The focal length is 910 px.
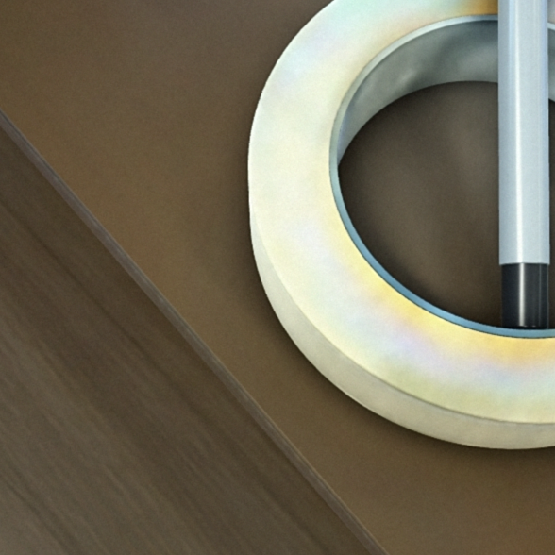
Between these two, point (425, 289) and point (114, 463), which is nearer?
point (425, 289)

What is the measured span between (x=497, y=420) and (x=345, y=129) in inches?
3.00

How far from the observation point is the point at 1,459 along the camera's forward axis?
0.323 meters

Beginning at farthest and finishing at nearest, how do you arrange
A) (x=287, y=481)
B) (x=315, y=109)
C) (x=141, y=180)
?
(x=287, y=481) → (x=141, y=180) → (x=315, y=109)

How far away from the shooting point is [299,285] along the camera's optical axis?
0.183 meters

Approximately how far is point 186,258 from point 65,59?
6.3 cm

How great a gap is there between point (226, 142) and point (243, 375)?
59mm

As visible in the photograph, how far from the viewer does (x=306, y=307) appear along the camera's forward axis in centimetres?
18.1

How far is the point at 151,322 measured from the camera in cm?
34.2

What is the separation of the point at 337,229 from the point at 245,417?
0.155 metres

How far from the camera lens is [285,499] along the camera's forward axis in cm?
31.8

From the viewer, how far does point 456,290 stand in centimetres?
20.9

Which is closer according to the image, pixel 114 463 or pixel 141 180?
pixel 141 180

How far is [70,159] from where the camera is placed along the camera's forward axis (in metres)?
0.221

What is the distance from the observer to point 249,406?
205mm

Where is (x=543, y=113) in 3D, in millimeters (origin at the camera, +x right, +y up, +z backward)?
(57, 35, -195)

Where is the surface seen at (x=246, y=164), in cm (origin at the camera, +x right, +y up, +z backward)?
(-0.7, 2.7, -22.1)
